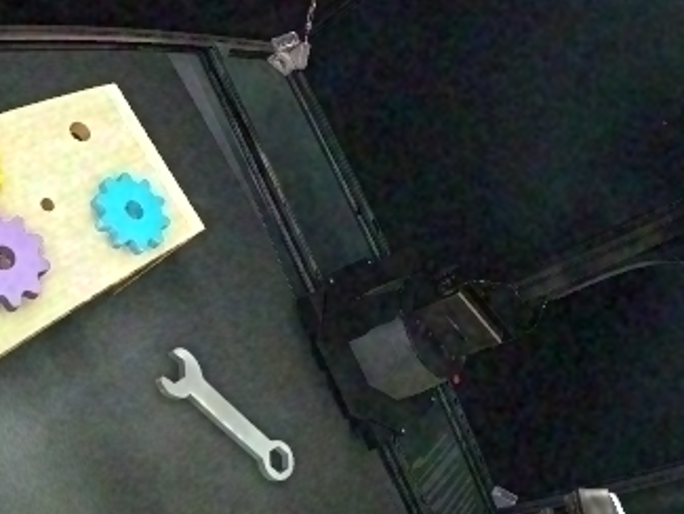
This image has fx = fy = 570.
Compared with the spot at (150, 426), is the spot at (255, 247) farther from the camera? yes
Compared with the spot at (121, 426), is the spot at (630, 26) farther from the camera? yes
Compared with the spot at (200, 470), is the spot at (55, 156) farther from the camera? no
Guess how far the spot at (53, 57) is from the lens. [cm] 49.5 cm
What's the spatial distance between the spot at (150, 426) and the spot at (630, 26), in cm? 65.3 cm
